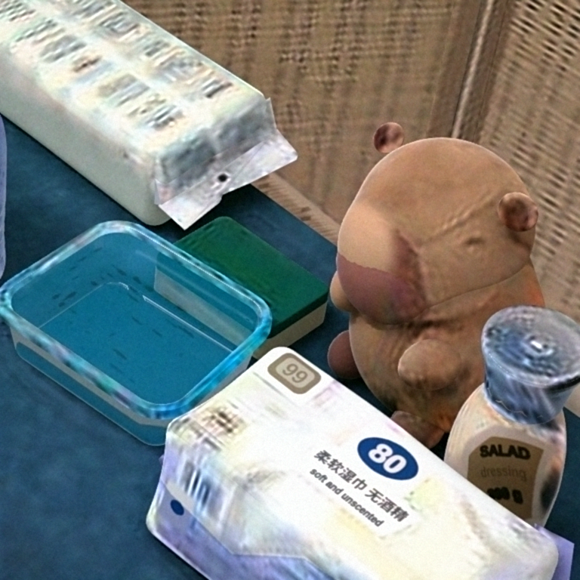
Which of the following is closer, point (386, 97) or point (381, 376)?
point (381, 376)

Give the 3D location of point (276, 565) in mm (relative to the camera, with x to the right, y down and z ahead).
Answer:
(-7, 146, 907)

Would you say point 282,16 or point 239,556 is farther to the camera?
point 282,16

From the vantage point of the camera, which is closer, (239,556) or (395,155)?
(239,556)

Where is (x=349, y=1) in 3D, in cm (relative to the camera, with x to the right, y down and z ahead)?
(6.5, -31.8, 188.7)

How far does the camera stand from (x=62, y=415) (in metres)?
1.03

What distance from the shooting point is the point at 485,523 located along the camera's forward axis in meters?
0.90

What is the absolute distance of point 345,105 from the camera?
2.00m

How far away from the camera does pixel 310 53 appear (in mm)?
1918

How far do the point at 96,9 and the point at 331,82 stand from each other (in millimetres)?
764

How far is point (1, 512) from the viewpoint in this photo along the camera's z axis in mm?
976

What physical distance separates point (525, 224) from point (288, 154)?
10.22 inches

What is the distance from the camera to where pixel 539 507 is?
3.106 ft

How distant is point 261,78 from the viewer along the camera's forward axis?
191.6 centimetres

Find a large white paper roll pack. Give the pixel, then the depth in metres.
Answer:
[109,114], 1.140 metres

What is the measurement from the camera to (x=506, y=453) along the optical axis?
3.013ft

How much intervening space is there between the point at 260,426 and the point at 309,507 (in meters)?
0.06

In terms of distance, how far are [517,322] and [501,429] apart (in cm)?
5.9
